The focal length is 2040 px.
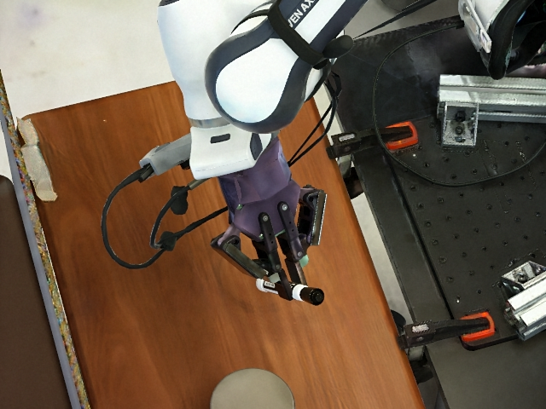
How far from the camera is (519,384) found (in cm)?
227.5

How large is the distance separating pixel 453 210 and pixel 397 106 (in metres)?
0.16

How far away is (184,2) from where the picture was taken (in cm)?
199.1

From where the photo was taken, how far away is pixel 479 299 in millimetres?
2315

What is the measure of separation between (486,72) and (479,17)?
0.14 meters

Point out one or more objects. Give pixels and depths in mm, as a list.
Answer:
- upright brown panel (30, 149): 2398 mm

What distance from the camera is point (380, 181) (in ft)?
7.90

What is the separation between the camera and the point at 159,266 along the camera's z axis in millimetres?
2323

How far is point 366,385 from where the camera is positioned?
2.25m

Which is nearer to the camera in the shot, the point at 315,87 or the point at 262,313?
the point at 315,87

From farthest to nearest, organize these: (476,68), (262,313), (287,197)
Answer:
(476,68)
(262,313)
(287,197)

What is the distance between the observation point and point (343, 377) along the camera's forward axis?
88.79 inches

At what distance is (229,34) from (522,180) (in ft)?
1.77

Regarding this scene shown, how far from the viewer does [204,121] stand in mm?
2043

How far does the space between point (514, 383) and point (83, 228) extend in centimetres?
52.1

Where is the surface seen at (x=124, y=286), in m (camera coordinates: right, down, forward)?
(-0.168, 0.093, 2.309)

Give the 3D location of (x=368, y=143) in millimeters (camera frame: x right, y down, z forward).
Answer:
(113, -72, 2407)

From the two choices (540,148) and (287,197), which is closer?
(287,197)
